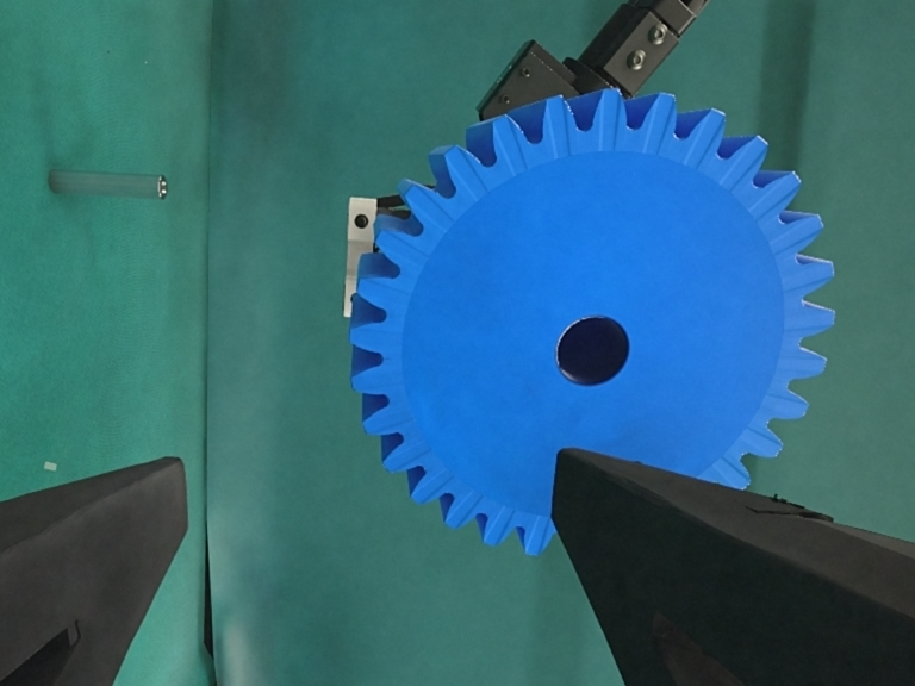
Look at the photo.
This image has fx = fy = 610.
The approach depth from the fingertips to the blue gear at x=516, y=309 is about 0.044 meters.
The lateral offset of the blue gear at x=516, y=309 from the gripper fingertips is 0.027 meters right.
I can touch the metal cylinder at x=66, y=178 with my fingertips by moving 0.151 meters left, 0.012 meters up and 0.232 meters forward.
